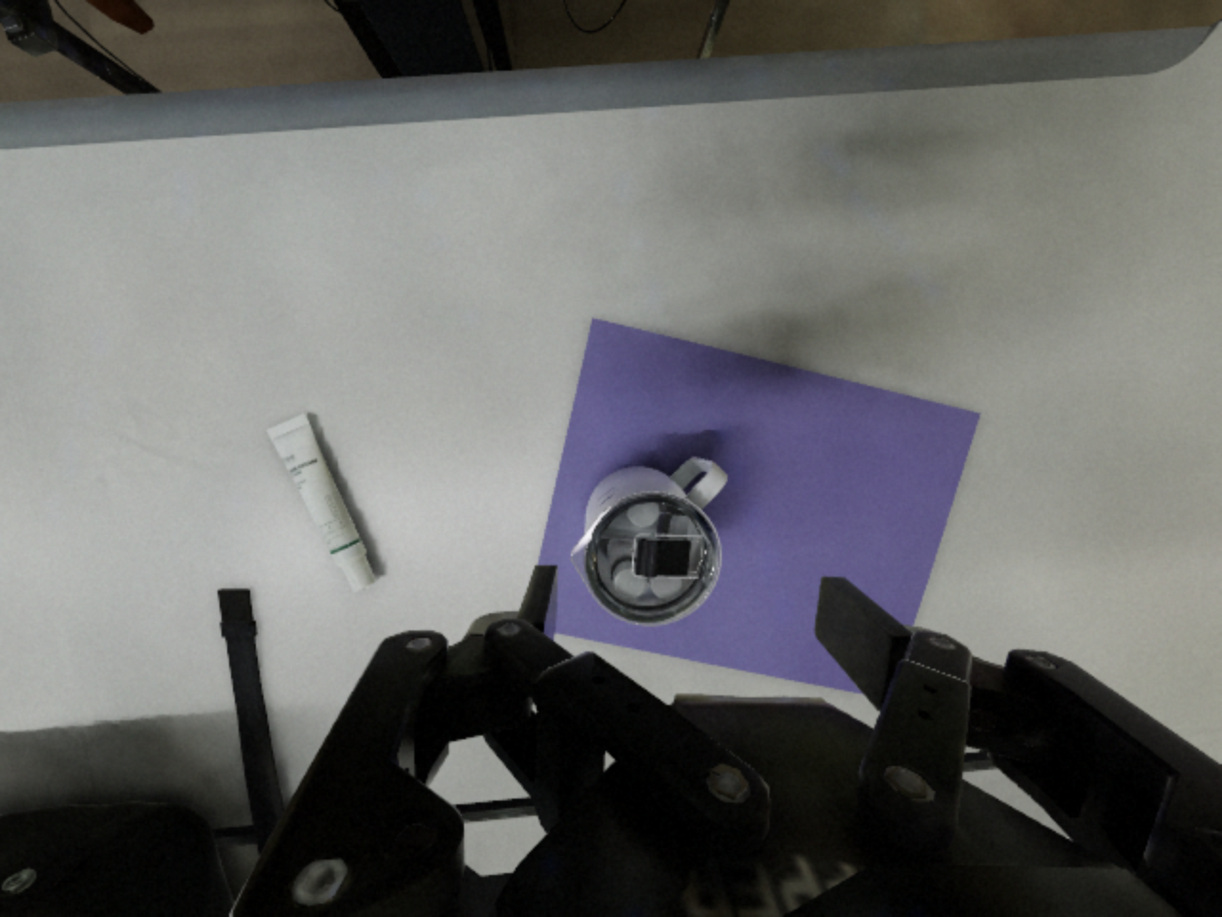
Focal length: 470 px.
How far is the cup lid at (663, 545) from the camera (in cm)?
29.1
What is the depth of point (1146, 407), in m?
0.40
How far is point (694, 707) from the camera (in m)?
0.09
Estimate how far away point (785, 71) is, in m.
0.35
